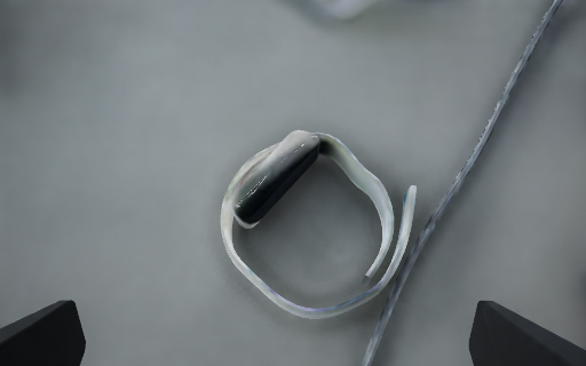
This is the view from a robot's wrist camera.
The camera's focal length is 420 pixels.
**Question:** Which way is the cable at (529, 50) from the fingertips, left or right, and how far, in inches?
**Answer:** Right 4 inches

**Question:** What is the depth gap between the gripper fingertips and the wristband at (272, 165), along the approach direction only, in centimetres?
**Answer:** Approx. 7 centimetres

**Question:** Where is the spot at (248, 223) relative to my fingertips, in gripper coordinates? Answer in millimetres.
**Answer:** Left 13 millimetres, down 11 millimetres, forward 63 millimetres

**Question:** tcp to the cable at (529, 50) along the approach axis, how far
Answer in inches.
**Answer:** Approx. 5 inches

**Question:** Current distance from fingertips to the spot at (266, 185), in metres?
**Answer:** Approx. 0.07 metres

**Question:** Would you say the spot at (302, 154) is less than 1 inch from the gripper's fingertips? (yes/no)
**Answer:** No

